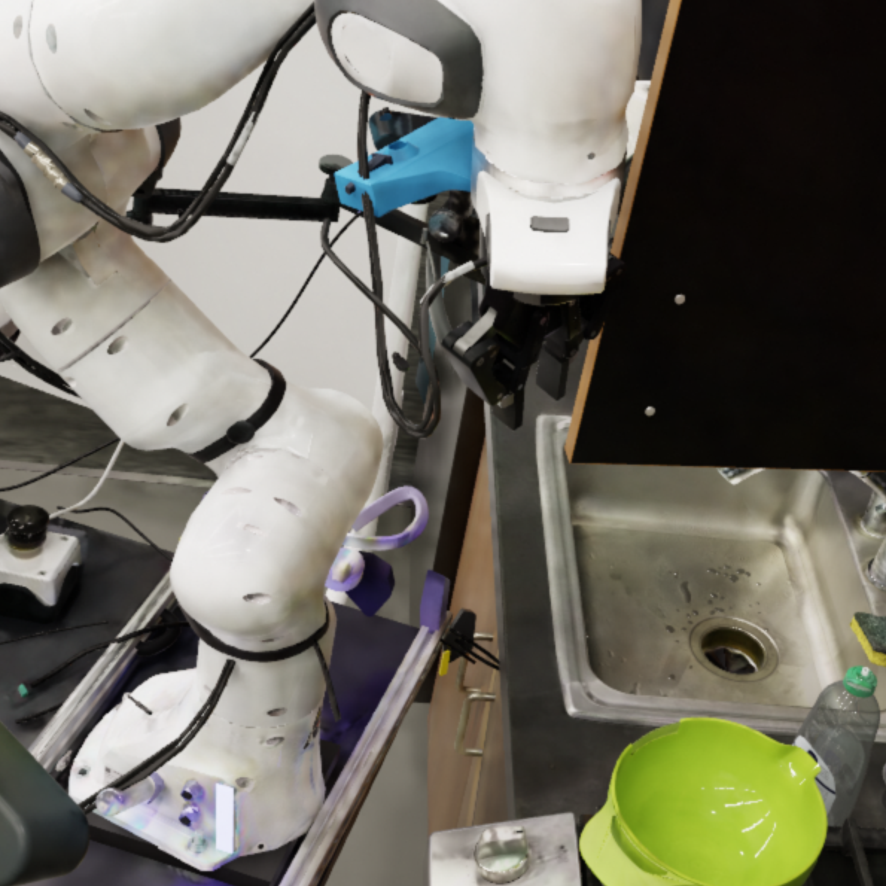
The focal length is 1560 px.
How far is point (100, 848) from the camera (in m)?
1.359
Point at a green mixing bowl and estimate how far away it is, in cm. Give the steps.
Location: (697, 836)
Edges: (610, 782), (815, 864)
Size in pixels = √((815 − 610)² + (864 − 782)²) = 221 px
True size ≈ 19.0 cm
Distance from the camera = focal length × true size ÷ size in pixels = 1560 × 19.0 ÷ 221 = 134.1 cm
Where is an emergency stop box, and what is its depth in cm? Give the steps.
Location: (32, 579)
Edges: (5, 616), (51, 531)
Size in pixels = √((51 − 5)² + (616 − 531)²) = 97 px
True size ≈ 9.4 cm
Distance from the camera = focal length × true size ÷ size in pixels = 1560 × 9.4 ÷ 97 = 151.2 cm
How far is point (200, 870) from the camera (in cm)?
135.6
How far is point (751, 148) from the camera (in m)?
1.030
